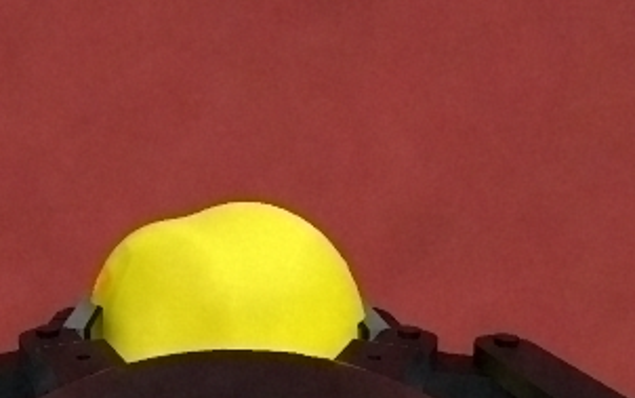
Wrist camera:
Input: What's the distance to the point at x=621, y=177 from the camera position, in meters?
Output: 0.321 meters from the camera.
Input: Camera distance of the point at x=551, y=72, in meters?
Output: The depth is 0.311 meters.
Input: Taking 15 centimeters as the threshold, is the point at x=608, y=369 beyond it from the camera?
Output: yep
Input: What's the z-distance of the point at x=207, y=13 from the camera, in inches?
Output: The point at x=207, y=13 sits about 11.4 inches away.
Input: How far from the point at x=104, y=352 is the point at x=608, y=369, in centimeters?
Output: Approximately 27.0 centimeters.
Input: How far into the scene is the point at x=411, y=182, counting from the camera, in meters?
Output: Approximately 0.309 meters.
